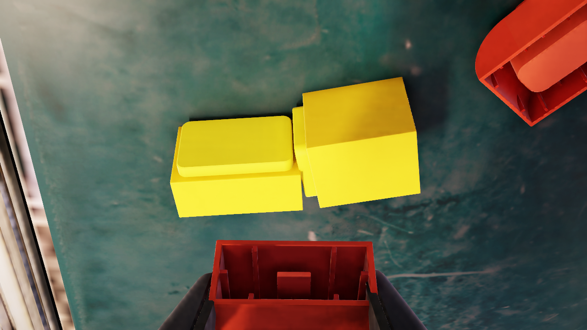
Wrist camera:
Query: Using depth, how far is the point at [61, 265] from the yellow toy brick located at [201, 167] (cm)? Leave out the unit.
Result: 12.8
Query: what is distance between the point at [312, 98] and the point at [267, 31]
Use cm. Leave out the unit.
Result: 3.2
Query: Estimate how far from the lens the point at [267, 31] is. Use cm. Leave out the unit.
Result: 22.2
Query: I'm checking: the yellow toy brick located at [201, 167] further than 14 centimetres from the camera?
Result: yes
